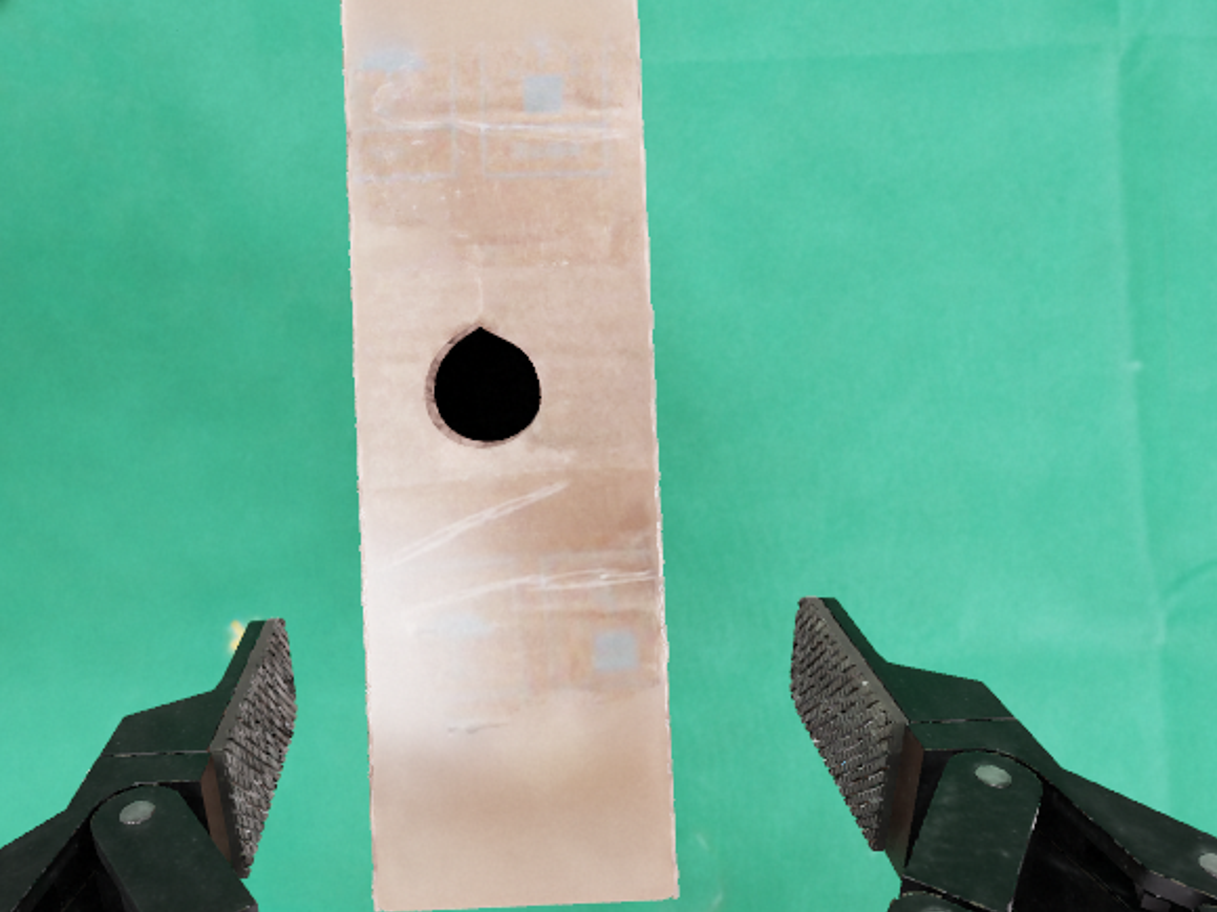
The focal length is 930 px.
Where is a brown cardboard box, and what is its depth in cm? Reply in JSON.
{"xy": [458, 353], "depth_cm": 20.1}
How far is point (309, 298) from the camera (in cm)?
40.5
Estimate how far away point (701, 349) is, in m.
0.406
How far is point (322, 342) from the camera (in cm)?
40.4
